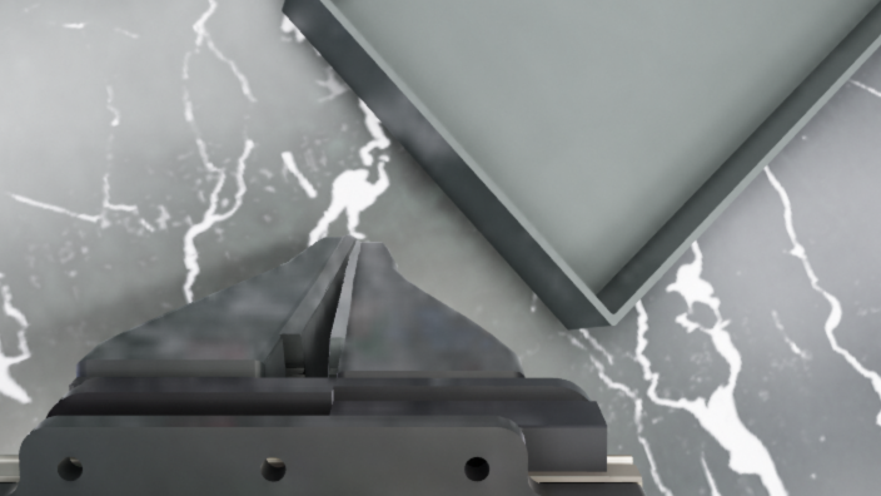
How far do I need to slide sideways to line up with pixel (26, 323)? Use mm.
Left 65mm.
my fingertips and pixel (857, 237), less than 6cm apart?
No.
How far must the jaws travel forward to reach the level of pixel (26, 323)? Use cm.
Roughly 1.4cm.
